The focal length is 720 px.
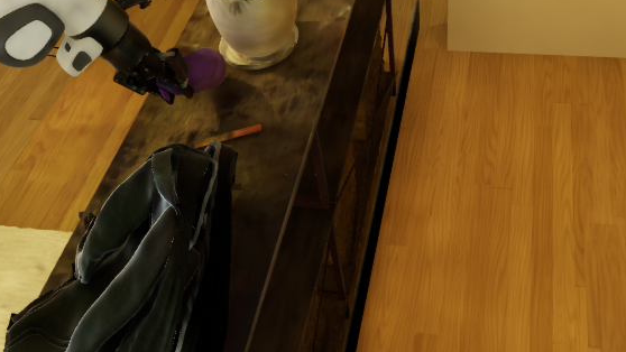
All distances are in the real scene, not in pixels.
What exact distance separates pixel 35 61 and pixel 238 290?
0.454 metres

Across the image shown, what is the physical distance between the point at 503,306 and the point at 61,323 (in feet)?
4.015

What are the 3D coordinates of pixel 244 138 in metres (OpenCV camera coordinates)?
(-0.125, -0.068, 1.309)

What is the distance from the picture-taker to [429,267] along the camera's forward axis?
199.0cm

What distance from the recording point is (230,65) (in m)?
1.457

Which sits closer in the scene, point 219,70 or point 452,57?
point 219,70

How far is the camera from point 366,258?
1870 mm

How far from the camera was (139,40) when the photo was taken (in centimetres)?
114.5

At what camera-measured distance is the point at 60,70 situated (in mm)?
2816

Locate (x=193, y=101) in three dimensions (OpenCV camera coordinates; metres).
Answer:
(-0.231, -0.144, 1.397)

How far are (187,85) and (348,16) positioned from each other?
17.42 inches

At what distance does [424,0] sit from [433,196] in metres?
1.026

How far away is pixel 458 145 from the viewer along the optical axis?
2291 mm

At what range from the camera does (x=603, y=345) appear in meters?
1.771

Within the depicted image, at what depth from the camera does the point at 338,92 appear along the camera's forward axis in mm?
1808

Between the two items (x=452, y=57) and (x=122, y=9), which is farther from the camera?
(x=452, y=57)

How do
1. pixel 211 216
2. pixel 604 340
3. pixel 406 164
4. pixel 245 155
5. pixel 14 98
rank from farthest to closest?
pixel 14 98 → pixel 406 164 → pixel 604 340 → pixel 245 155 → pixel 211 216
